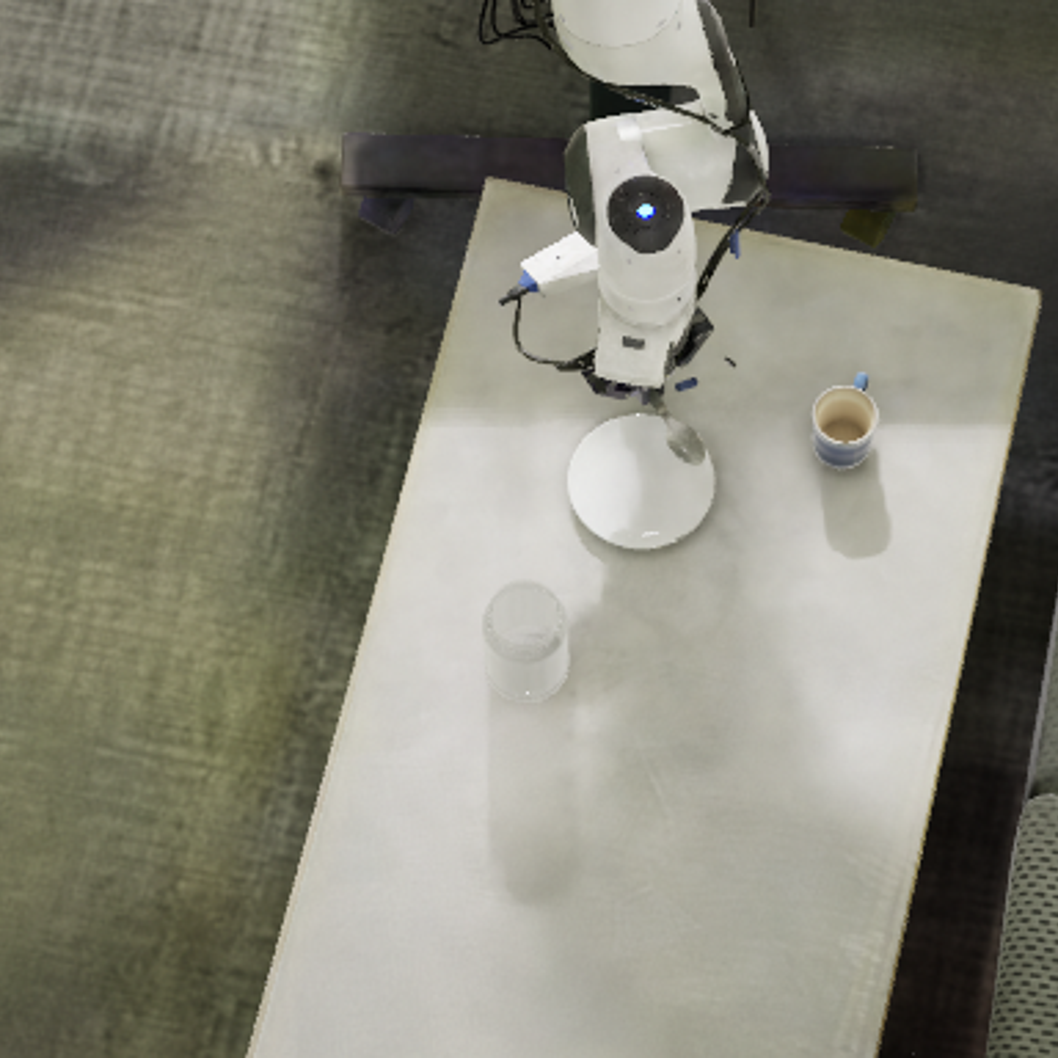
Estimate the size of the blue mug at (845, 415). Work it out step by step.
Actual size ≈ 7.8 cm
Opposite edges: (845, 385), (845, 467)
Size in pixels = 467 − 385 = 82 px
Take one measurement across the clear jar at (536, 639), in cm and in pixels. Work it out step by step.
Actual size ≈ 7.5 cm
Opposite edges: (485, 643), (566, 638)
Size in pixels = √((566 − 485)² + (643 − 638)²) = 81 px
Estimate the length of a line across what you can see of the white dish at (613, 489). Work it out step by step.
Actual size ≈ 13.7 cm
Opposite edges: (582, 440), (693, 526)
Size in pixels = √((693 − 582)² + (526 − 440)²) = 140 px
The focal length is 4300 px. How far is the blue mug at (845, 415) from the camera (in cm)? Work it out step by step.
Depth = focal length × actual size / size in pixels = 4300 × 7.8 / 82 = 409.0 cm
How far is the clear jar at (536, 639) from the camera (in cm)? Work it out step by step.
Depth = focal length × actual size / size in pixels = 4300 × 7.5 / 81 = 398.1 cm
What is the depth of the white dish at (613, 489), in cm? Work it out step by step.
Depth = focal length × actual size / size in pixels = 4300 × 13.7 / 140 = 420.8 cm
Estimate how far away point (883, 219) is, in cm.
465.9
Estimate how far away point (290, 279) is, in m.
4.712
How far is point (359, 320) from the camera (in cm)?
468.9
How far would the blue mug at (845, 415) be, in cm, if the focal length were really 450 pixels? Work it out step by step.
Depth = focal length × actual size / size in pixels = 450 × 7.8 / 82 = 42.8 cm
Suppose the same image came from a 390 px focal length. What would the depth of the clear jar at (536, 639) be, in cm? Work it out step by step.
Depth = focal length × actual size / size in pixels = 390 × 7.5 / 81 = 36.1 cm
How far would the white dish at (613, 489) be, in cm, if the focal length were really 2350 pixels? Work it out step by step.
Depth = focal length × actual size / size in pixels = 2350 × 13.7 / 140 = 230.0 cm
